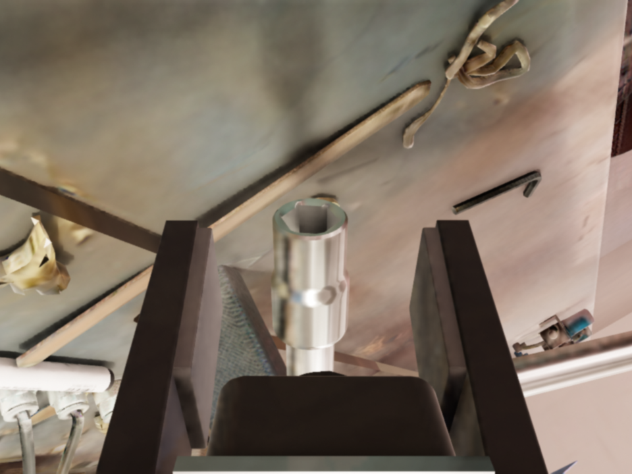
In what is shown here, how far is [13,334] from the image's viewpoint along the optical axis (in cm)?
31.1

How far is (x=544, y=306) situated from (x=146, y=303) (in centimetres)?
100.5

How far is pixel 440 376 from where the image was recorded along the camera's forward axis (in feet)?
0.397

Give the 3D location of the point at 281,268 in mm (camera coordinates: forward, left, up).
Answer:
(176, 9, -8)

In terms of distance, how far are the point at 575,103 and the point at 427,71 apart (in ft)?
0.532

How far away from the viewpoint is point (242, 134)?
28.6cm

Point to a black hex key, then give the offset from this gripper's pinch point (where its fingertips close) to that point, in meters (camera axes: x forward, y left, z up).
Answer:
[501, 189], offset (0.338, -0.135, 0.041)

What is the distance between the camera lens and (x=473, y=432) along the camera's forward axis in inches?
4.28

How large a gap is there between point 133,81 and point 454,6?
0.138 meters

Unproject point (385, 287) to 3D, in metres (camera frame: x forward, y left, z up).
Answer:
(0.569, -0.059, -0.043)

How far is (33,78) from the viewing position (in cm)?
20.8

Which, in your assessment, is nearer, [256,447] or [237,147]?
[256,447]

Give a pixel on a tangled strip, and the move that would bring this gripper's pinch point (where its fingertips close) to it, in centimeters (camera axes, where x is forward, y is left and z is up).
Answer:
(458, 62), offset (15.5, -6.4, 8.6)

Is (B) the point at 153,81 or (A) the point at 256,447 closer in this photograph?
(A) the point at 256,447

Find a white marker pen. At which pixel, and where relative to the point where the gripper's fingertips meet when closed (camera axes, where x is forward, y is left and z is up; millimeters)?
[57,377], offset (197, 134, -66)

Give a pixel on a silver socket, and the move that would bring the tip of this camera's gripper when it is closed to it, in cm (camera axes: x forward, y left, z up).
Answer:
(307,299), offset (2.9, 0.3, -0.9)

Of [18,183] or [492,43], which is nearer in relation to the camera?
[18,183]

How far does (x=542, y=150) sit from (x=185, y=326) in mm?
403

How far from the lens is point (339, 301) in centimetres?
18.1

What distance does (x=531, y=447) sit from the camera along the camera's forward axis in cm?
10.2

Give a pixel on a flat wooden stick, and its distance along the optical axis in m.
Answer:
(411,96), 0.318 m

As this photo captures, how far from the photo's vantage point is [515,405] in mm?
108
